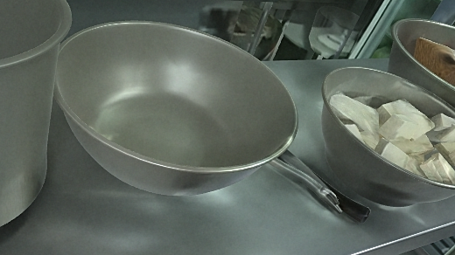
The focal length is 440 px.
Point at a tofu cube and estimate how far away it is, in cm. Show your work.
Pixel: (402, 127)
Edge pixels: (387, 120), (411, 137)
Size in pixels = √((411 − 387)² + (137 − 120)²) = 29 px
Real size ≈ 2.9 cm
Depth = focal length × real size ÷ size in pixels = 440 × 2.9 ÷ 29 = 44.0 cm
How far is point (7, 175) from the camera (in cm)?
27.9
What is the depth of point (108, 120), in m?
0.424
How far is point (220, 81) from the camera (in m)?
0.464
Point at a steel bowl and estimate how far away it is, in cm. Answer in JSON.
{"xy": [135, 119], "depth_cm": 44.0}
